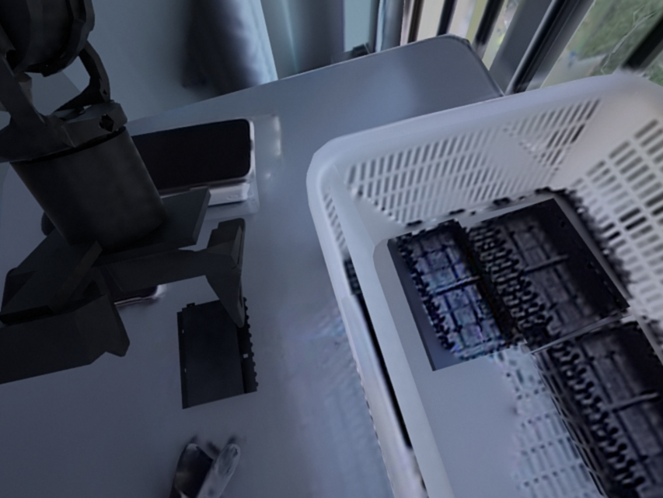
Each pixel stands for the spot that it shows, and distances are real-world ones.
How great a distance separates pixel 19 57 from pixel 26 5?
0.067 ft

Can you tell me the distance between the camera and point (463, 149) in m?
0.300

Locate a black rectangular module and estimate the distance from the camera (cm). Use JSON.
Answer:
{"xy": [530, 278], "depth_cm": 33.0}

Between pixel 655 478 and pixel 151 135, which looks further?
pixel 151 135

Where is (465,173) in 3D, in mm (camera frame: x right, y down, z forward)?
(122, -69, 322)

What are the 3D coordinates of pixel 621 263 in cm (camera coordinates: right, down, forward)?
(26.3, 1.3, 32.1)

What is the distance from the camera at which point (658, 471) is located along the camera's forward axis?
26.8cm

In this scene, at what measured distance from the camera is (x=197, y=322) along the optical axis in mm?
334

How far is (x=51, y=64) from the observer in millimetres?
173

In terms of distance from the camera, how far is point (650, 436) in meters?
0.277

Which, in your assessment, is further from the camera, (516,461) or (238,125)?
(238,125)

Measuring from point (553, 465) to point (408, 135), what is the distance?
0.289 meters

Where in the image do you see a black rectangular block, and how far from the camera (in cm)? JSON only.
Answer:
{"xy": [220, 339], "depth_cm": 32.7}

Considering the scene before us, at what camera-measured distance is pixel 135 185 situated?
194mm

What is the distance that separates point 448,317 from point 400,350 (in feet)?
0.182

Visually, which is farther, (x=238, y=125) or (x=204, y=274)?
(x=238, y=125)

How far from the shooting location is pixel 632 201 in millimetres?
305

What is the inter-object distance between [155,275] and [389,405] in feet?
0.512

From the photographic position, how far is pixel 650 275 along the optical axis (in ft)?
0.989
